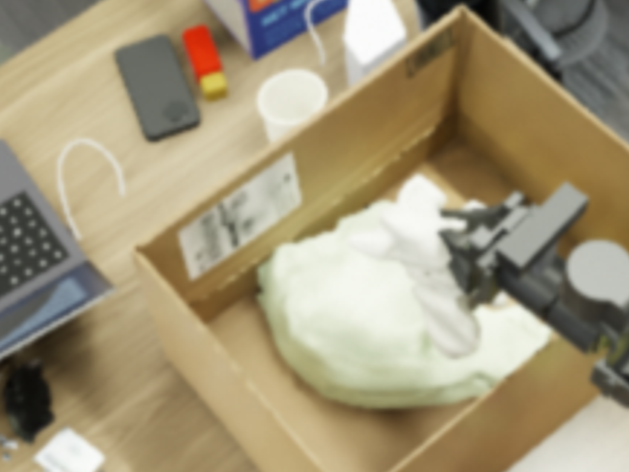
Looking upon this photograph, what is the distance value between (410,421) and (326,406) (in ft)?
0.310

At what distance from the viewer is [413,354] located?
1.718 meters

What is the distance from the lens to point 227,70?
201.2cm

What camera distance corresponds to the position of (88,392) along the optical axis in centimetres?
179.8

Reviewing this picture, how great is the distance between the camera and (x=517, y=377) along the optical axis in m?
1.517

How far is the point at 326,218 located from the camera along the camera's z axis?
183.2 centimetres

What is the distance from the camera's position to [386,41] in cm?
185.7

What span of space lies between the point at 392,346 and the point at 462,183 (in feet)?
0.888

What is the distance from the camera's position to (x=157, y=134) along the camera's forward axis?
6.412ft

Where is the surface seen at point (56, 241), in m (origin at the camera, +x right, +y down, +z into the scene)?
(-0.311, 0.007, 1.883)

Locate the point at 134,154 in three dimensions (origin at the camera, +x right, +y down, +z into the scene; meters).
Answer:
(-0.224, -0.101, 1.956)

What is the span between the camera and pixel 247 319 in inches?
71.52

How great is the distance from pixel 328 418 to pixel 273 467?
13.4 centimetres

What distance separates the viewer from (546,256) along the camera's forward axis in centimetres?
138.6

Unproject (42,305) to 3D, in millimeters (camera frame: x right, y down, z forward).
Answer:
(-306, 78, 1754)
